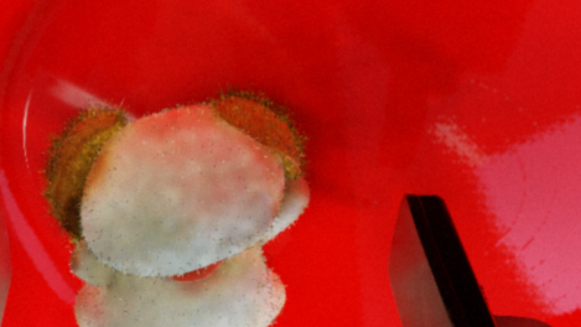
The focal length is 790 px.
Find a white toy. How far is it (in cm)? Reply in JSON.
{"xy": [202, 234], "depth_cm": 13.0}
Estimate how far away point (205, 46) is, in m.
0.147
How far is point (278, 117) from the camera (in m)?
0.144
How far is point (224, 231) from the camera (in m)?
0.133
